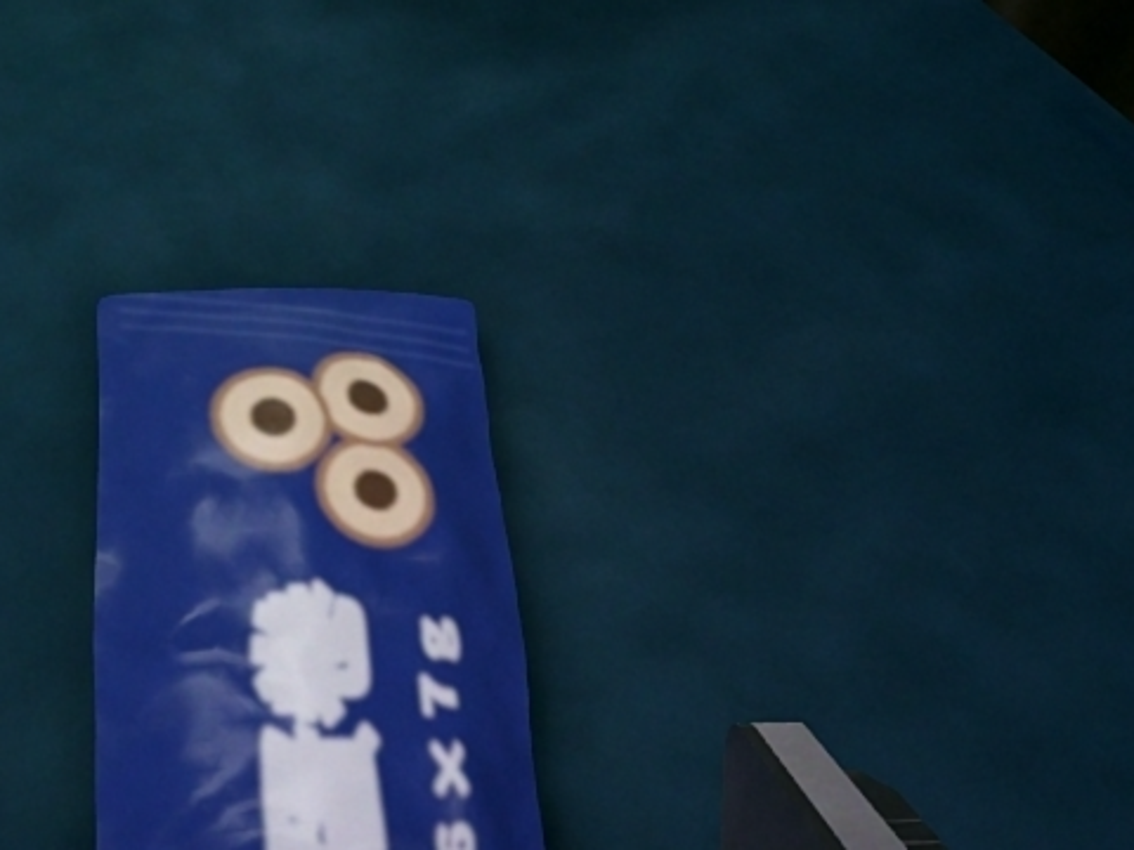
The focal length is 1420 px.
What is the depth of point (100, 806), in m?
0.191
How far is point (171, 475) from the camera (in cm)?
21.4
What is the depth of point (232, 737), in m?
0.190
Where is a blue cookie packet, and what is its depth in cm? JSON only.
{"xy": [331, 721], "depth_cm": 19.0}
